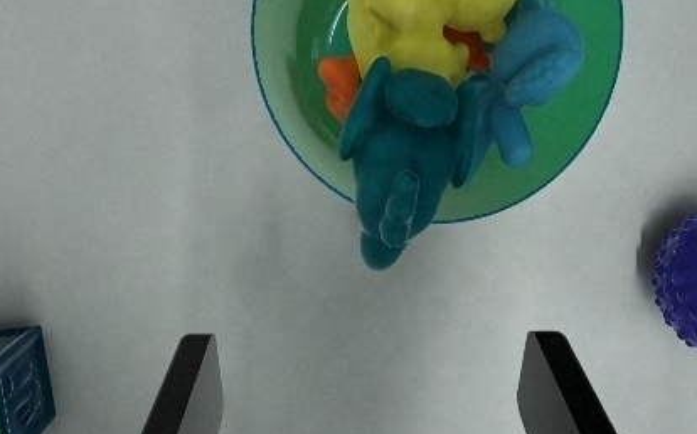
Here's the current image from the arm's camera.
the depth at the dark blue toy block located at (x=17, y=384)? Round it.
29 cm

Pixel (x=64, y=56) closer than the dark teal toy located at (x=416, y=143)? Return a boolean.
false

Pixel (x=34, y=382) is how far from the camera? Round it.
31 cm

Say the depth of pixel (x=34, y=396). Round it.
30 cm

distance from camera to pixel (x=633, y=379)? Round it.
36 cm

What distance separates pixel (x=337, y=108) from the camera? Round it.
29 cm

